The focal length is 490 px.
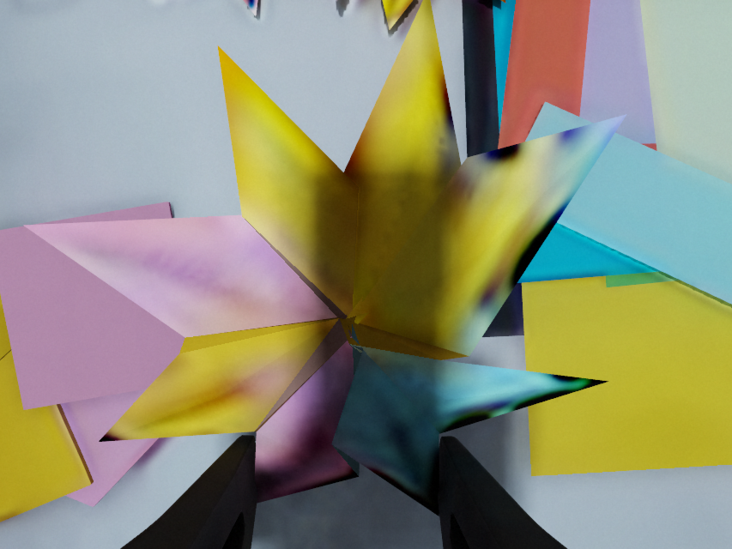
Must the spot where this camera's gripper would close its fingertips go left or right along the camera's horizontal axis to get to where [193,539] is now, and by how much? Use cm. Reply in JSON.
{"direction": "left", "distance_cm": 2.0}

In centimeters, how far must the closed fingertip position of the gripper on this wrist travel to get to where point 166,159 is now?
14.4

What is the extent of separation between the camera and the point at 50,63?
0.191 meters

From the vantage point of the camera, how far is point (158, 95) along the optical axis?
7.55 inches

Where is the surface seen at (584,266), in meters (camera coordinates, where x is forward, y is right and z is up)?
(0.193, 0.083, 0.003)

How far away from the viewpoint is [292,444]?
0.311 feet

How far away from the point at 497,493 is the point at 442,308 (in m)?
0.031

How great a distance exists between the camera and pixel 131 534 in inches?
8.13

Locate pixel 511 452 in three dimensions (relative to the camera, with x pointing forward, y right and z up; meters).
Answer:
(0.204, 0.059, -0.073)

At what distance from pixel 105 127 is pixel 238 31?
0.214 ft

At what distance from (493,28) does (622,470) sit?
0.589 ft

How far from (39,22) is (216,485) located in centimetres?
20.2

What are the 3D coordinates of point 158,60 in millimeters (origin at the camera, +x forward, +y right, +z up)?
(191, -82, 84)

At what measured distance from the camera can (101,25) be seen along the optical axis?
19.0 centimetres

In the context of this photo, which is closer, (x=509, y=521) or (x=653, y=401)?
(x=509, y=521)

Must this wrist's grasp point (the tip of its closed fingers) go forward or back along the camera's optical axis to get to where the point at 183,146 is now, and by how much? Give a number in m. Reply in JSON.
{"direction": "forward", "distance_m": 0.087}

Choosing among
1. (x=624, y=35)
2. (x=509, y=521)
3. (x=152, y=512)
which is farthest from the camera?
(x=152, y=512)

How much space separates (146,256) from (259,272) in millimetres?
19

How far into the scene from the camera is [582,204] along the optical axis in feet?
0.611

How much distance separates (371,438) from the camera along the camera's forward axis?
0.308 ft

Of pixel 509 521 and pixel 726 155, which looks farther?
pixel 726 155

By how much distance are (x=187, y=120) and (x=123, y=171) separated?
0.109 ft

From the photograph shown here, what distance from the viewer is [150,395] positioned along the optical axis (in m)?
0.091

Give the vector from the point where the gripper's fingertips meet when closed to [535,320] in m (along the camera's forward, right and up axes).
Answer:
(0.088, 0.070, 0.022)

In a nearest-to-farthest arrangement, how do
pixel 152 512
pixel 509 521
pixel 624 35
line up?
pixel 509 521 → pixel 624 35 → pixel 152 512

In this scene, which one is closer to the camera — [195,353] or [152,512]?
[195,353]

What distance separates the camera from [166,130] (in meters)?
0.193
